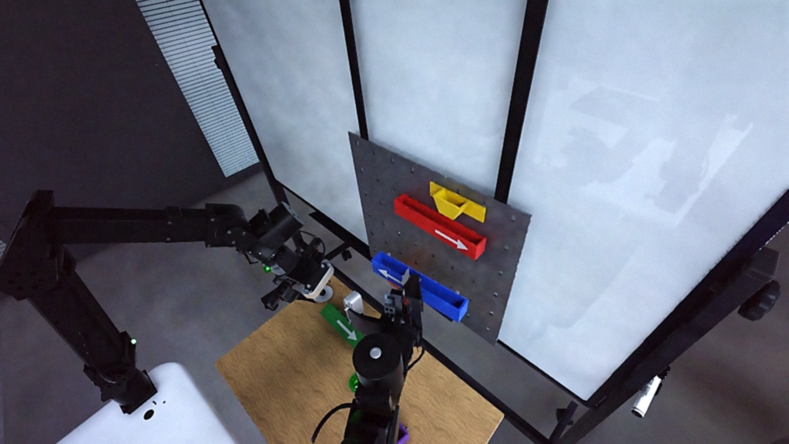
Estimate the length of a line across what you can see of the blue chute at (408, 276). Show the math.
Physical size ~ 19.5 cm
Opposite edges: (374, 256), (466, 311)
Size in pixels = sqrt((466 - 374)**2 + (311 - 256)**2) = 107 px
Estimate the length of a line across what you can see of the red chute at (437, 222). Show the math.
Physical size ~ 19.6 cm
Opposite edges: (396, 198), (484, 250)
Size in pixels = sqrt((484 - 396)**2 + (250 - 198)**2) = 102 px
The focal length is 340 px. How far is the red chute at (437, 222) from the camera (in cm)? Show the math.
Distance = focal length * physical size / size in pixels = 340 * 19.6 / 102 = 65.3 cm
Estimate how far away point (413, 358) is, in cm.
74.6
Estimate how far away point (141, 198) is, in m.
2.10
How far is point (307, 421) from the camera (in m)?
0.67
